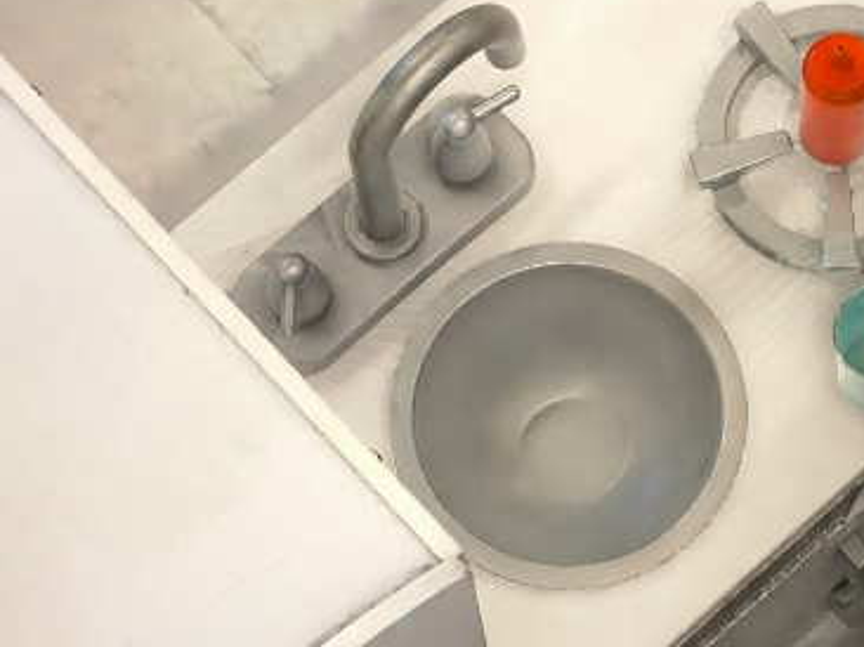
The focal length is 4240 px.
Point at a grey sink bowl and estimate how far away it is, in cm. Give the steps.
Pixel: (617, 416)
Edges: (455, 281), (687, 545)
Apparent size = sqrt((687 - 455)^2 + (545 - 281)^2) = 351 px
Physical size ≈ 16.5 cm
Distance from the camera = focal length * physical size / apparent size = 4240 * 16.5 / 351 = 199.3 cm
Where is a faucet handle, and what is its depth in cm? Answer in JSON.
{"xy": [456, 147], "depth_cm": 193.7}
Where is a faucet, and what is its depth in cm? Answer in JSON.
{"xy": [376, 152], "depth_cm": 184.6}
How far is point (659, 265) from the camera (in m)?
1.973
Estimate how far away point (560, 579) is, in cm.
192.1
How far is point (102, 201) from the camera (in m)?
1.580
